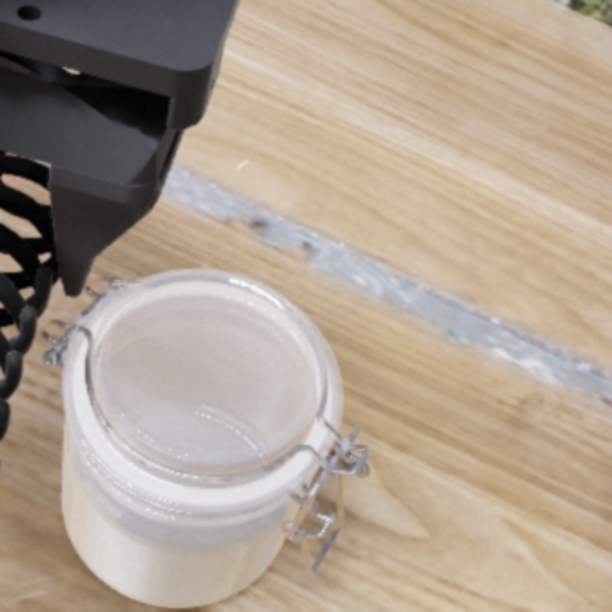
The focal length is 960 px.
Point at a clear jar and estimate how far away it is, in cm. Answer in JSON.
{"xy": [162, 480], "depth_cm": 25.2}
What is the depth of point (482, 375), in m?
0.40
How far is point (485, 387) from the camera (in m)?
0.39
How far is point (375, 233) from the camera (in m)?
0.43
